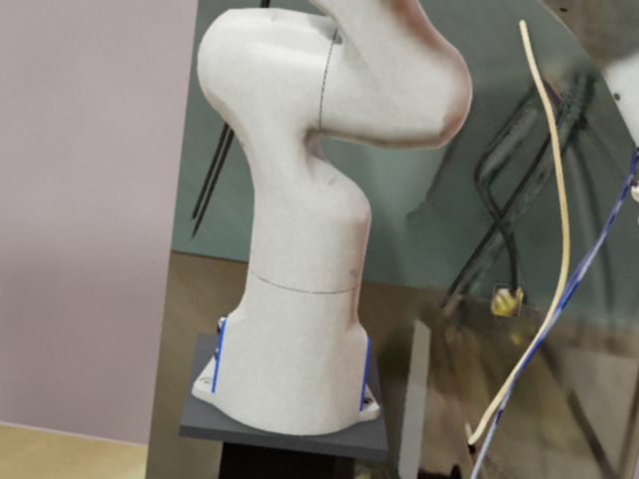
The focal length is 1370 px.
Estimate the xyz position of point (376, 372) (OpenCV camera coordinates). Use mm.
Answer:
(62, 144, 1484)

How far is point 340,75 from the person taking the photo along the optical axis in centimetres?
121.5

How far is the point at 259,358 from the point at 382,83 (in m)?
0.295

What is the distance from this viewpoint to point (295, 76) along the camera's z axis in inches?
48.23

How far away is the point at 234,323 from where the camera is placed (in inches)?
52.28

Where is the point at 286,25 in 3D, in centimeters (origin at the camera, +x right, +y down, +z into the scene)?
(-3.0, -19.3, 123.9)

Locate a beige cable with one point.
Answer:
(541,89)

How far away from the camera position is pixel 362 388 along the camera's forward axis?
1.352 metres

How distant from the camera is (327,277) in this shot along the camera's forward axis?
128.0 centimetres

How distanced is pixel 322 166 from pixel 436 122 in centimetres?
12.8

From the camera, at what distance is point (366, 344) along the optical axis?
1.342m

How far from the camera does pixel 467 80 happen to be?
124.0 cm

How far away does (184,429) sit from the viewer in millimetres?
1298

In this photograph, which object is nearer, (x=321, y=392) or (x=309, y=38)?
(x=309, y=38)

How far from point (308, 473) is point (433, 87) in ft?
1.387

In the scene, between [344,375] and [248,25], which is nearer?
[248,25]

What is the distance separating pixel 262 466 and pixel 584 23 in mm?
616

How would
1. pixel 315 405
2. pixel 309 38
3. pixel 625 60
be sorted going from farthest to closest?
1. pixel 315 405
2. pixel 309 38
3. pixel 625 60
